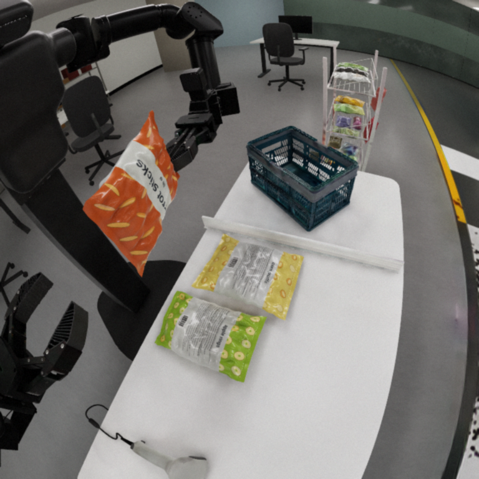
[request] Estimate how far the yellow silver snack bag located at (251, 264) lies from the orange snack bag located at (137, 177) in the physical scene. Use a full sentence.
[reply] From the orange snack bag located at (137, 177) to the yellow silver snack bag located at (251, 264) it is 36.0 centimeters.
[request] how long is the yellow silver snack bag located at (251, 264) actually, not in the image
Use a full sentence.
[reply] The longest visible dimension of the yellow silver snack bag located at (251, 264) is 23.6 centimeters.
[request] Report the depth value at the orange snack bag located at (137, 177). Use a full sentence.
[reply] Seen from the camera, the orange snack bag located at (137, 177) lies at a depth of 30.4 centimeters.
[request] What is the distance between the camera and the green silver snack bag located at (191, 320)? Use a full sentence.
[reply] The green silver snack bag located at (191, 320) appears at a camera distance of 51.7 centimeters.
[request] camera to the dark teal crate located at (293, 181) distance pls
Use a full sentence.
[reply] Seen from the camera, the dark teal crate located at (293, 181) lies at a depth of 63.5 centimeters.
